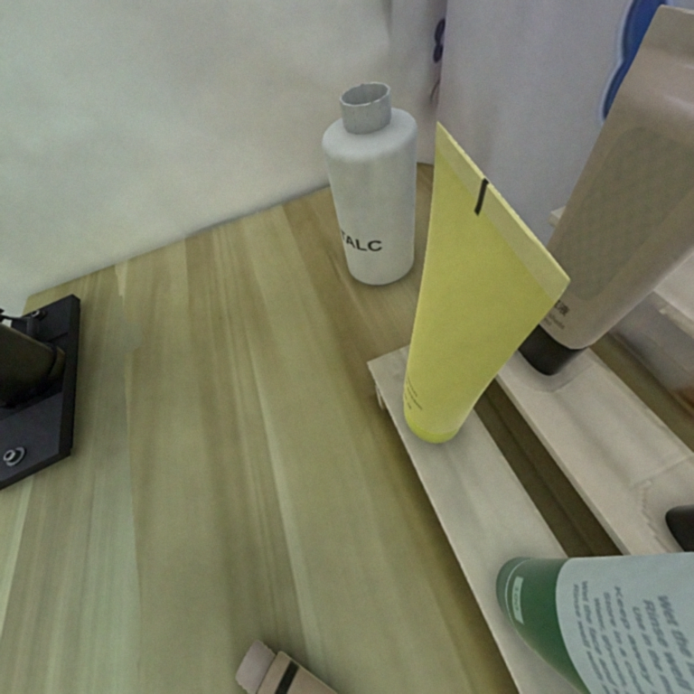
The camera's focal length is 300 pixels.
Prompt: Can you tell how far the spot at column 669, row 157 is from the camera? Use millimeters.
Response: approx. 70 mm

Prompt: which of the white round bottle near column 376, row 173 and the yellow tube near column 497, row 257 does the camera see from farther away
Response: the white round bottle

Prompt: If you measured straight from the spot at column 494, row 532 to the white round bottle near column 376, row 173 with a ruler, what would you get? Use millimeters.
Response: approx. 227 mm

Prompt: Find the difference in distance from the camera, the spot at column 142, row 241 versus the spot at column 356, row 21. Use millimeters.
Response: approx. 104 mm

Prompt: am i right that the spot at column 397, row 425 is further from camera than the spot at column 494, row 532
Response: yes

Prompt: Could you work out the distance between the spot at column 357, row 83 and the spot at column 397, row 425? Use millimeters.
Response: approx. 370 mm

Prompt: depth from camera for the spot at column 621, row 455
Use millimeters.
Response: approx. 127 mm

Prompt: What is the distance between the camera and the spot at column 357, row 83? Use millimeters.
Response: approx. 330 mm

